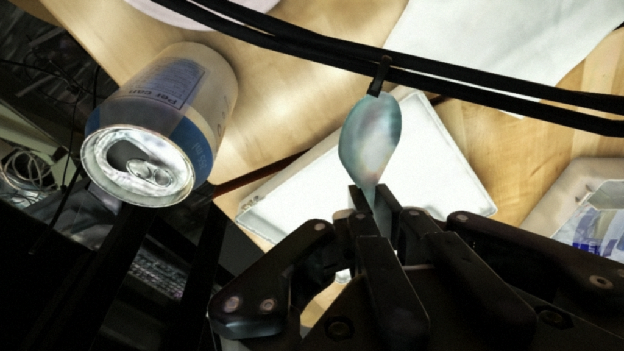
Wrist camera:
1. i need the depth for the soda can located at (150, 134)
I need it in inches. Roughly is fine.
Approximately 5 in
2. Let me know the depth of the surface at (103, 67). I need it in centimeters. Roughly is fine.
Approximately 23 cm
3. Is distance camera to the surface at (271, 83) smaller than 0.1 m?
No
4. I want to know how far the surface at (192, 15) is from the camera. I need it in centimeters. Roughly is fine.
Approximately 9 cm
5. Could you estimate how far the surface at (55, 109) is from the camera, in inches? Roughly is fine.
Approximately 48 in
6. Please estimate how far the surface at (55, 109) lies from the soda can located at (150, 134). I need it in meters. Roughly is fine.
Approximately 1.51 m
